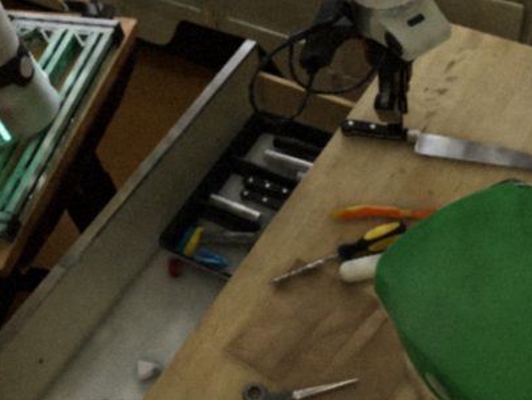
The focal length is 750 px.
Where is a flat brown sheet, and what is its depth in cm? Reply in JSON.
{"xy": [336, 319], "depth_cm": 95.5}
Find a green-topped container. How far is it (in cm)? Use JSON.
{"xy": [498, 283], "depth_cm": 69.0}
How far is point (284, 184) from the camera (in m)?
1.298
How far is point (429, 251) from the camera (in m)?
0.729
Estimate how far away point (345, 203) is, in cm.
105.4
